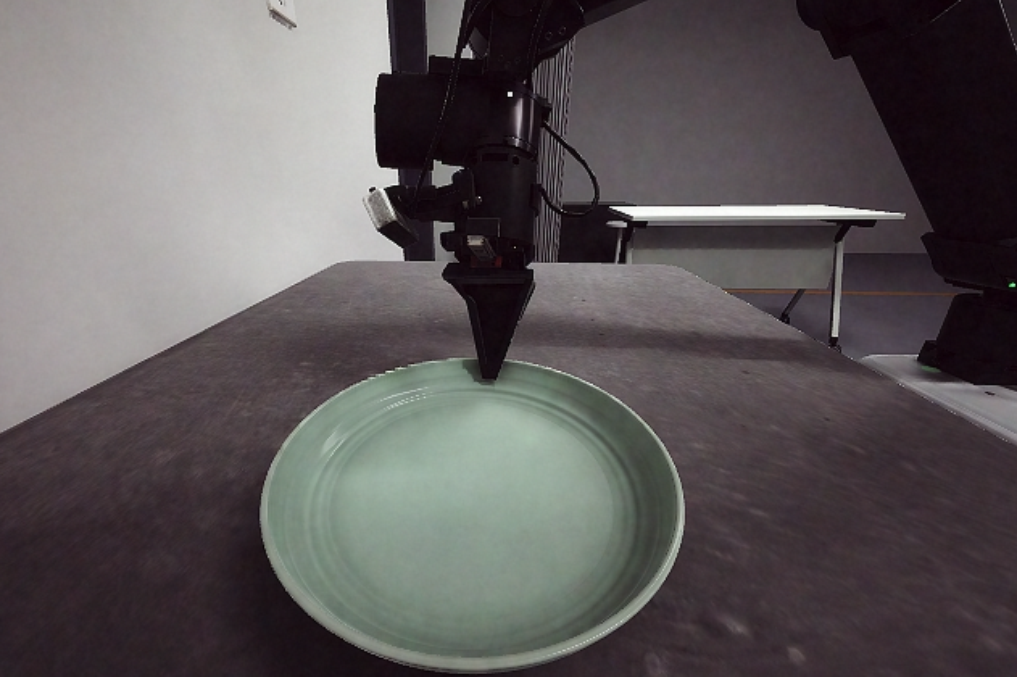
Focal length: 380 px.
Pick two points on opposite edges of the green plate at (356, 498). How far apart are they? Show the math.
True size ≈ 18.0 cm
Opposite edges: (259, 515), (684, 515)
Size in the image = 684 - 259 = 425 px
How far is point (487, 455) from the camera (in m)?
0.226
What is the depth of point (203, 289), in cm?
51.7
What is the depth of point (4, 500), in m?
0.242
